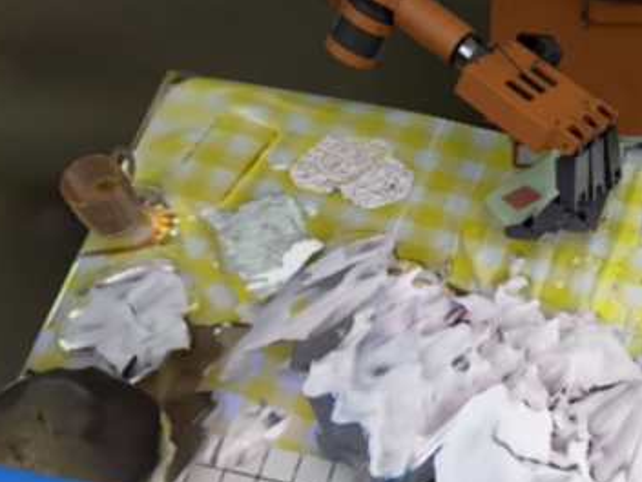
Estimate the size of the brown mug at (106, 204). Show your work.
Real size ≈ 11.0 cm
Endpoints: (91, 155), (117, 237)
Size in the image = √((117 - 91)² + (237 - 155)²) = 86 px
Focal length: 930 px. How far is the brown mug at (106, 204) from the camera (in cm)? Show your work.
Distance from the camera = focal length · real size / size in the image = 930 · 11.0 / 86 = 119.0 cm
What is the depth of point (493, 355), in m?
1.009
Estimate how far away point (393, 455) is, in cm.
89.2
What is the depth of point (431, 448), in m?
0.894
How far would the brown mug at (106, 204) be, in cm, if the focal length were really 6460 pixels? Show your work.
Distance from the camera = focal length · real size / size in the image = 6460 · 11.0 / 86 = 826.3 cm
